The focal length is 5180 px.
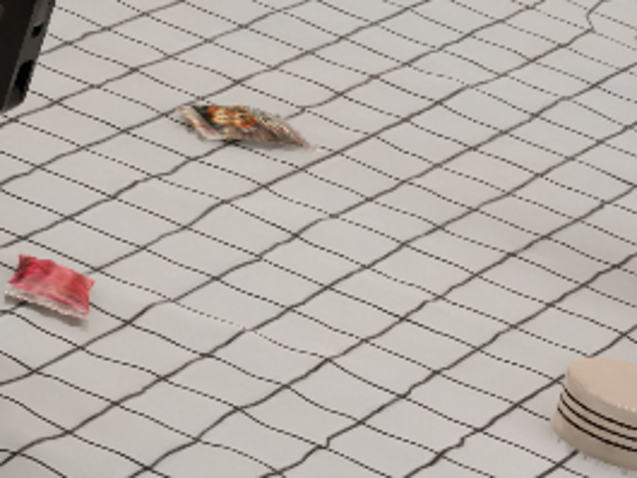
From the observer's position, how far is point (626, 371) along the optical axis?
2278 mm

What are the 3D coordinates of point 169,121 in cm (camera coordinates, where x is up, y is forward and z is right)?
(5.7, 252.1, -7.2)

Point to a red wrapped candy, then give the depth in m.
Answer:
(68, 289), 2.226 m

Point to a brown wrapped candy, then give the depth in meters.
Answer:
[217,123], 2.515 meters

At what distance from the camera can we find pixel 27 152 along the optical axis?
7.913 feet

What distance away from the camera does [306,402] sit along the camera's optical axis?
2.207 metres

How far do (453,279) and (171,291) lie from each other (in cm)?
17.6

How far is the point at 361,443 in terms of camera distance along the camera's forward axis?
217.9cm

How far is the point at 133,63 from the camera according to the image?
8.493 ft

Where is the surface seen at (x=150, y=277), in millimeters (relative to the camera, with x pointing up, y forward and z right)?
(-17, 2300, -75)

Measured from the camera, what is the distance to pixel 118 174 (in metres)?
2.416

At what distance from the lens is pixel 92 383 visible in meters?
2.155

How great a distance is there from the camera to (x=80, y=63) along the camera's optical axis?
2567 mm
